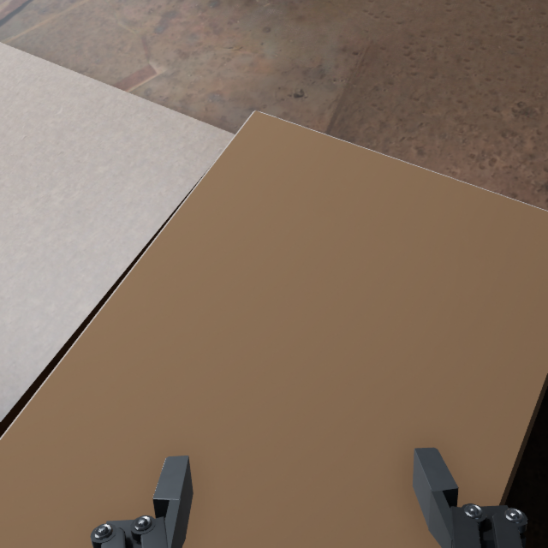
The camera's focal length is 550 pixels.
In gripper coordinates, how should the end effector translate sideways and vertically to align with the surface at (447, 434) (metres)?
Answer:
0.061 m right, then 0.014 m down
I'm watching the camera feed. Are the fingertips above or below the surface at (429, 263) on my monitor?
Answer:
below
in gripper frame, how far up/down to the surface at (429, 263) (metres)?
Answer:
0.039 m up
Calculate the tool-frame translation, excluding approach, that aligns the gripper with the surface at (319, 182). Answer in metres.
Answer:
0.018 m right, then 0.070 m up
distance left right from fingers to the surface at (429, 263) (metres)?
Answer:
0.066 m right
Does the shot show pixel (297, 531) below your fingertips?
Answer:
yes
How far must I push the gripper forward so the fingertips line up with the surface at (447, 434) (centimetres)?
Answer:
3.9 cm
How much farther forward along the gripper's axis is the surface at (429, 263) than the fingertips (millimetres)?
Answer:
98 mm
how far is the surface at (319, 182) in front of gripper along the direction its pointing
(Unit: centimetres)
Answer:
14.2 cm
